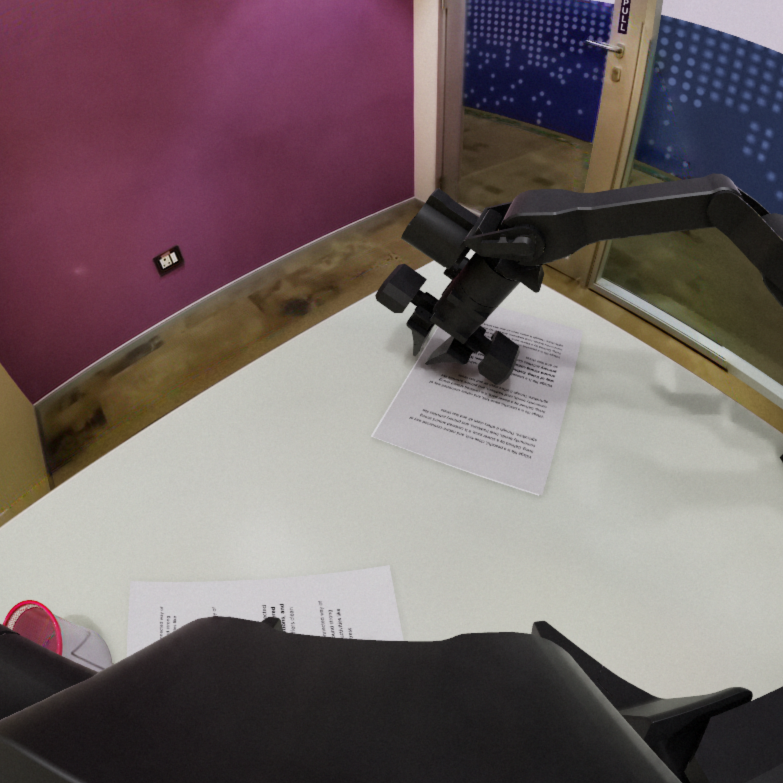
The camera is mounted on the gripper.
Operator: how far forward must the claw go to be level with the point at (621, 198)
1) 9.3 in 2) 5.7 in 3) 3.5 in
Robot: 1
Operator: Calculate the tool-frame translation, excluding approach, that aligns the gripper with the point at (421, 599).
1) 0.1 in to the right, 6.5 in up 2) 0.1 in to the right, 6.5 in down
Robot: 2
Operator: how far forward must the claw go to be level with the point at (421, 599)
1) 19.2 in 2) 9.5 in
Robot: 2
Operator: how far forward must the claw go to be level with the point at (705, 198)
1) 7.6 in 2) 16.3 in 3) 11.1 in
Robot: 1
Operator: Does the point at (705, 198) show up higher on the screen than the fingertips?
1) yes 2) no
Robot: 1
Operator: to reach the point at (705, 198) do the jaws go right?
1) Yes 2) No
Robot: 1
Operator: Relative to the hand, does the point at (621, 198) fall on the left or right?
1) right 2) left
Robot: 1
